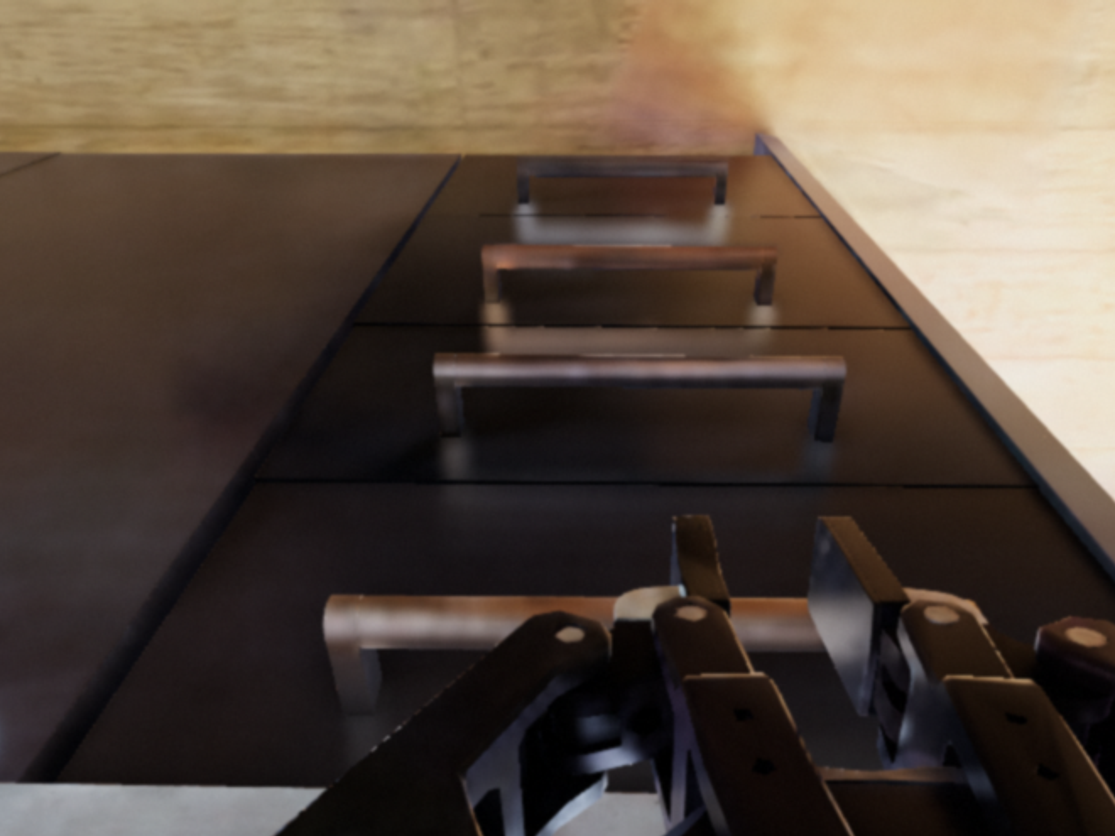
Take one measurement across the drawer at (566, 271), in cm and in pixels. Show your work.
Actual size ≈ 31.2 cm
Edge pixels: (388, 270), (866, 273)
Size in pixels = √((866 - 388)² + (273 - 270)²) = 478 px
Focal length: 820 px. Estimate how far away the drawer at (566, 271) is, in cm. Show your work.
Depth = focal length × actual size / size in pixels = 820 × 31.2 / 478 = 53.5 cm
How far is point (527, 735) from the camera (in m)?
0.127
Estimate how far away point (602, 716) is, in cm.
12.2
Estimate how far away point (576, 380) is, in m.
0.340
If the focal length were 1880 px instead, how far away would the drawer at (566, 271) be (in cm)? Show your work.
Depth = focal length × actual size / size in pixels = 1880 × 31.2 / 478 = 122.7 cm
